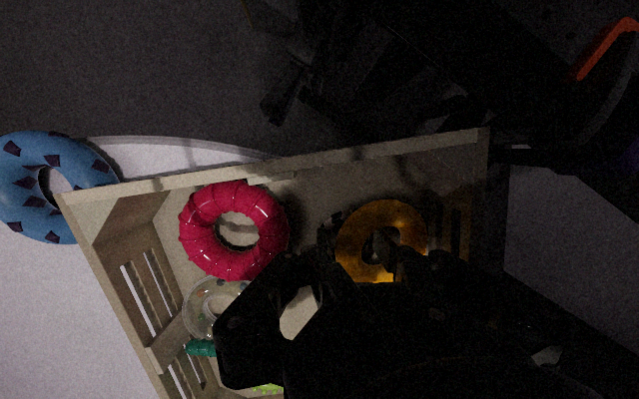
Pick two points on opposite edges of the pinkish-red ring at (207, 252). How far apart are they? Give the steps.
True size ≈ 8.9 cm
Opposite edges: (192, 261), (270, 194)
Apparent size = sqrt((270 - 192)^2 + (261 - 194)^2) = 103 px
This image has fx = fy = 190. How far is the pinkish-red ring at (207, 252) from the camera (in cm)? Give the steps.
Depth = focal length * true size / apparent size = 190 * 8.9 / 103 = 16.4 cm
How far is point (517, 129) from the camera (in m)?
0.16
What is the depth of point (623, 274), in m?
0.86
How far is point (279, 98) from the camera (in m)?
0.18
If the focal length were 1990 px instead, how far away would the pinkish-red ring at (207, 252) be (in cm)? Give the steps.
Depth = focal length * true size / apparent size = 1990 * 8.9 / 103 = 172.0 cm
